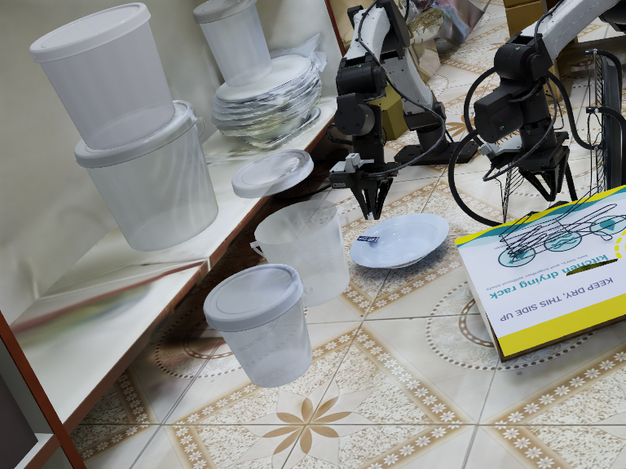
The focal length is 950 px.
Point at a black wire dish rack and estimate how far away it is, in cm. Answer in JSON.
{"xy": [610, 111], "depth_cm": 164.3}
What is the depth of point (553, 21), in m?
1.560
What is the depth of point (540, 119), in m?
1.583
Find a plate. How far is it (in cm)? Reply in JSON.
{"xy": [416, 235], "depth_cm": 189.7}
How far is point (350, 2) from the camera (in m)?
2.347
